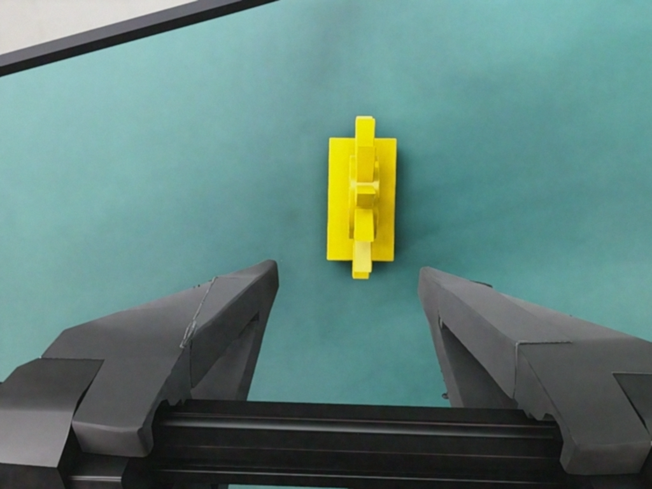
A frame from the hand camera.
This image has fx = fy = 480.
(1) Where's the point at <427, 262> relative to the claw, left or right?
Solution: right
(2) remaining TCP advance to the yellow spiky block at pixel <357, 220> in mm?
Solution: ~6 mm
(3) Along the direction of approach, how far does the point at <427, 262> lie ahead of the tips in mm?
Solution: ~37 mm
(4) Are the gripper and the yellow spiky block at pixel <357, 220> aligned to within 30 mm? Yes or no?
Solution: yes
(5) How should I move, left or right, to get my gripper in line with the point at <235, 139>?
Solution: left
(6) Relative to where the hand is now, is the point at <612, 288> left or right?
Solution: right
(7) 20 mm forward along the gripper axis — would that still leave it short of the point at <612, 288>? Yes or no?
Solution: yes
